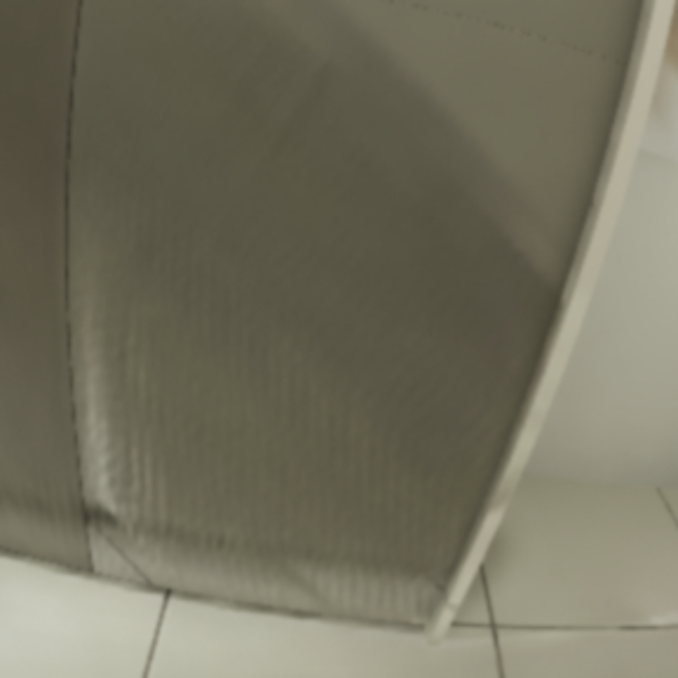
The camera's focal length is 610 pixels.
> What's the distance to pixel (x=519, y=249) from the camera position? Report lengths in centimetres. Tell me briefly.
51.7 centimeters, roughly.
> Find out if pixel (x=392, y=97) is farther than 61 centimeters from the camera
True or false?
False
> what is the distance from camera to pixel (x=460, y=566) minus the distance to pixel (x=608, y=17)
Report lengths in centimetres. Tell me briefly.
26.7 centimeters more distance.
